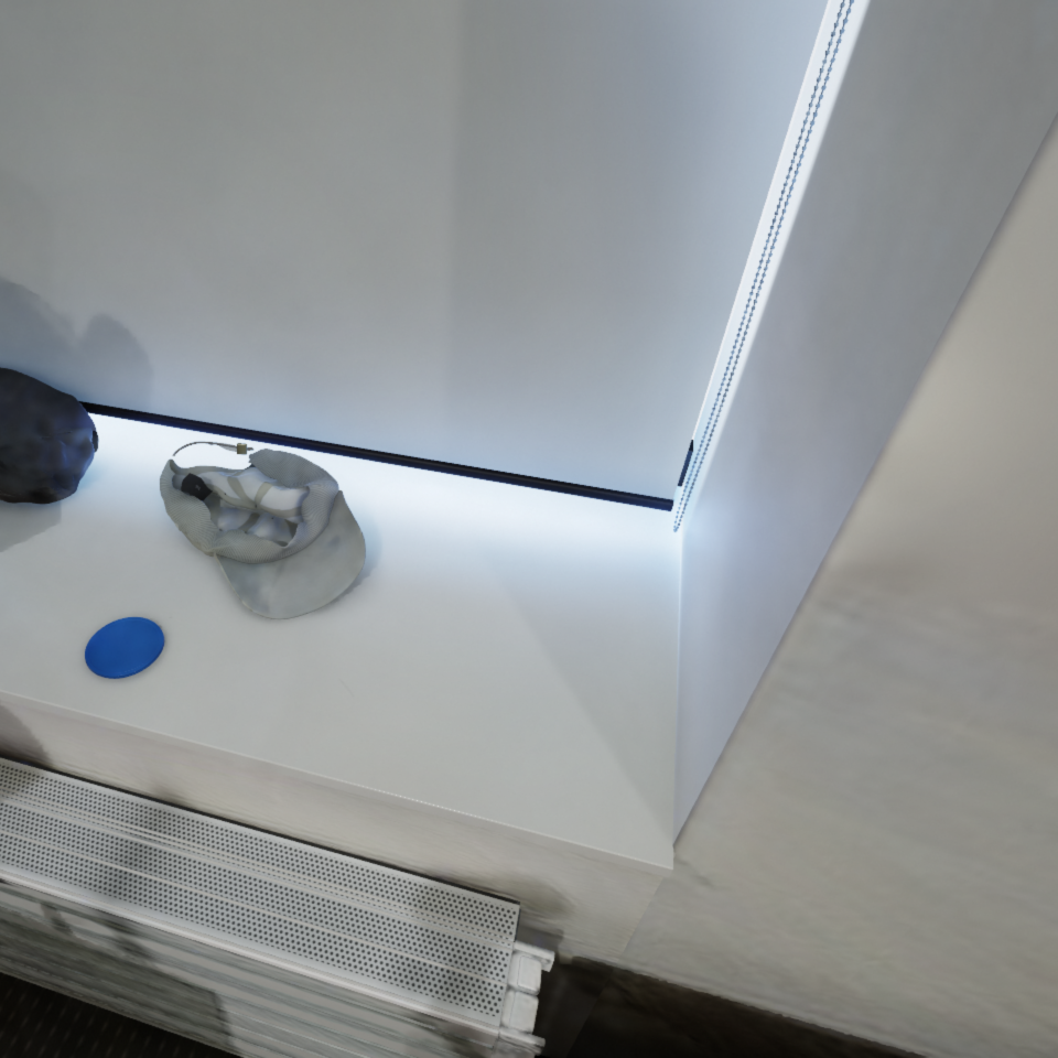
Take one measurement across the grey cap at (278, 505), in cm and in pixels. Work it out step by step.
Actual size ~ 17.4 cm
Edges: (216, 560), (322, 468)
Apparent size = sqrt((322 - 216)**2 + (560 - 468)**2) = 140 px
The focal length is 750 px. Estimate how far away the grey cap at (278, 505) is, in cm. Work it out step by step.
Distance = focal length * actual size / apparent size = 750 * 17.4 / 140 = 93.2 cm
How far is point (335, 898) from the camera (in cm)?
76.5
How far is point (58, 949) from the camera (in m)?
0.922
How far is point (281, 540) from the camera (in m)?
0.896
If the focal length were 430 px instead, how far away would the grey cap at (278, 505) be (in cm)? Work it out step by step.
Distance = focal length * actual size / apparent size = 430 * 17.4 / 140 = 53.4 cm
